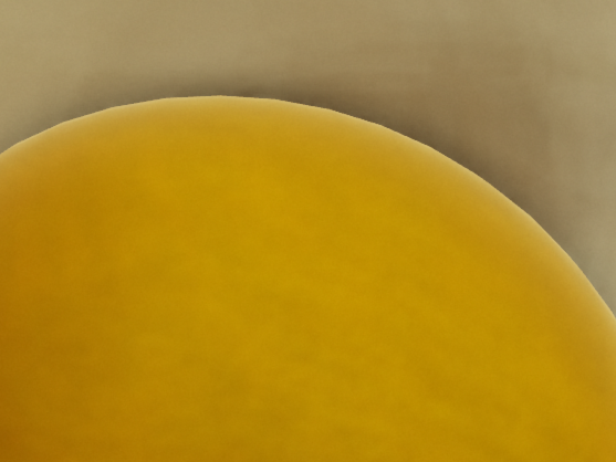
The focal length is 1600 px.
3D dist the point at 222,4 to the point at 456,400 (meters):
0.06
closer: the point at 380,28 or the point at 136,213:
point at 136,213
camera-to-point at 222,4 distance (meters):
0.16
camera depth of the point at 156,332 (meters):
0.11
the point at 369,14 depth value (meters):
0.16
